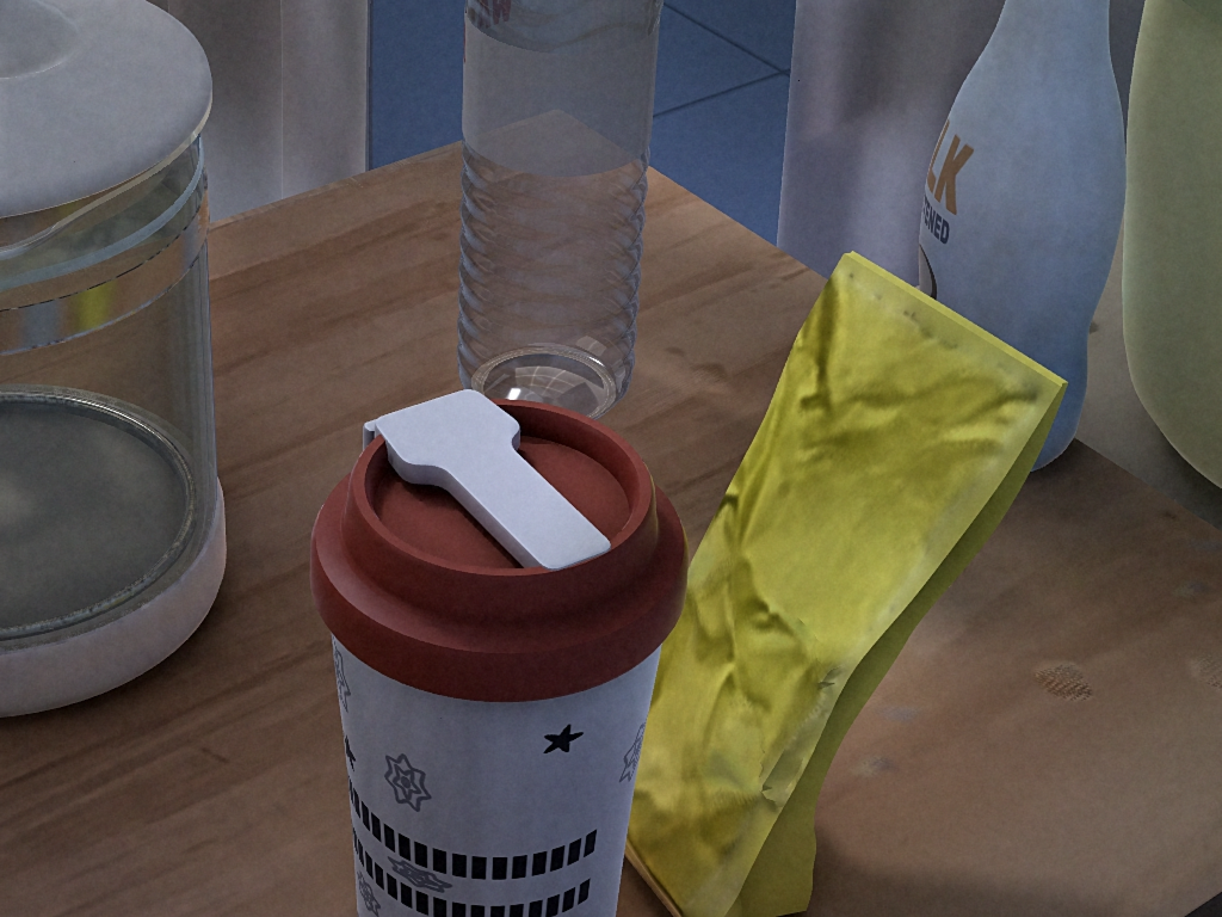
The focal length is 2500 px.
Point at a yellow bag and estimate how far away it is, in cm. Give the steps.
Pixel: (862, 441)
Edges: (660, 900), (959, 314)
Span in the image = sqrt((959 - 660)**2 + (900 - 314)**2) = 658 px
Real span ~ 17.9 cm
Depth = focal length * real span / span in the image = 2500 * 17.9 / 658 = 68.0 cm
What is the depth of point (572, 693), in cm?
54.8
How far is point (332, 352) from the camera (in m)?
0.935
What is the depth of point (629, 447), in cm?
57.7
